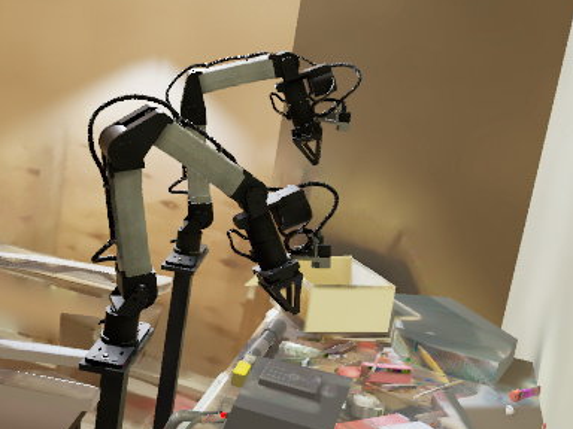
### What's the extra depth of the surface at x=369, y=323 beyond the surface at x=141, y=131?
Approximately 0.44 meters.

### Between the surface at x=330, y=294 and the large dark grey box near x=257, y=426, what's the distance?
Roughly 0.67 meters in a straight line.

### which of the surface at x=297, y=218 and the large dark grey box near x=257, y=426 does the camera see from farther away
The surface at x=297, y=218 is more distant.

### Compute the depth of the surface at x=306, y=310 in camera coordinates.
1.77 meters from the camera.

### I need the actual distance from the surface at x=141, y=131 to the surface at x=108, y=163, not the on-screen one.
They're about 0.08 meters apart.

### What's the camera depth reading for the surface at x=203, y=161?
Estimated at 1.47 meters.

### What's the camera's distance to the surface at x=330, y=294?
Close to 1.78 meters.

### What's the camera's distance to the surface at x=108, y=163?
1.40 meters from the camera.

